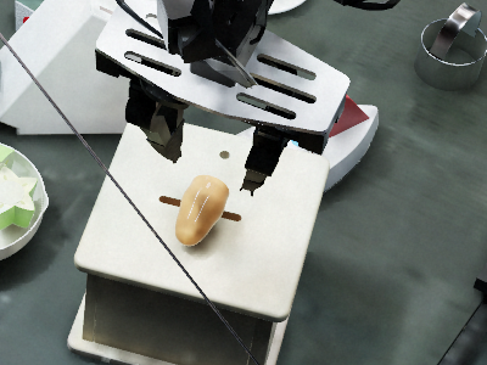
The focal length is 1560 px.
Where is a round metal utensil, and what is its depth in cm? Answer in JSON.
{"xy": [453, 29], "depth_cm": 127.4}
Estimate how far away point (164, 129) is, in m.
1.00
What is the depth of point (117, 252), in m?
1.07
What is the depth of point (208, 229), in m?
1.07
